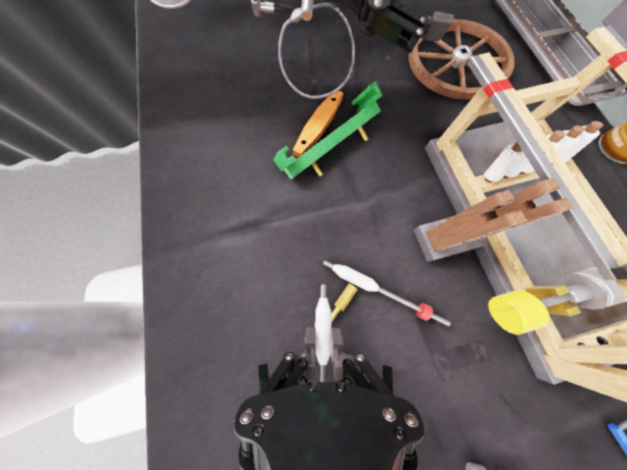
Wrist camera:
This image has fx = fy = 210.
> Let me know the depth of the grey utensil holder at pixel (541, 42). (in centimeters) Format: JSON
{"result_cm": 27.9}
> What is the distance between the camera and the point at (469, 29)? (in centimeters) Format: JSON
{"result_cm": 30.1}
> How much distance lies between the grey utensil holder at pixel (541, 42) and the green wooden beam at pixel (365, 109), point to point? (in centimeters) Format: JSON
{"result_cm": 26.8}
> what is distance between the point at (612, 358) and the point at (469, 29)
(in centimeters) Format: JSON
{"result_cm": 41.5}
